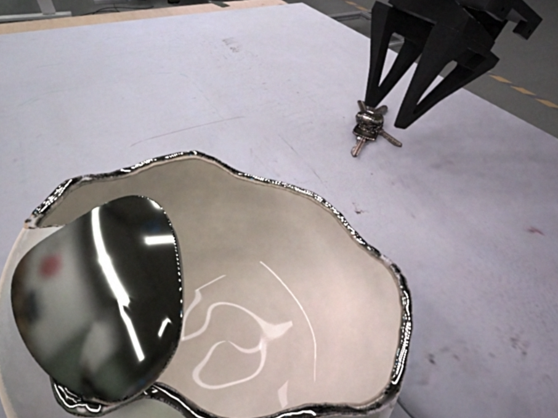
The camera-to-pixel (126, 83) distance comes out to three hundred seventy-three millimetres.
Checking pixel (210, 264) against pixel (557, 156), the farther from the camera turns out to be pixel (557, 156).
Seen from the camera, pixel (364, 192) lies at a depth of two hundred seventy millimetres.
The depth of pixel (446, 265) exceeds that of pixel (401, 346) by one hundred thirty-three millimetres.
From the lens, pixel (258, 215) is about one hundred eighty millimetres away.
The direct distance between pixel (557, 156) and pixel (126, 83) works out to four hundred fifty-nine millimetres.
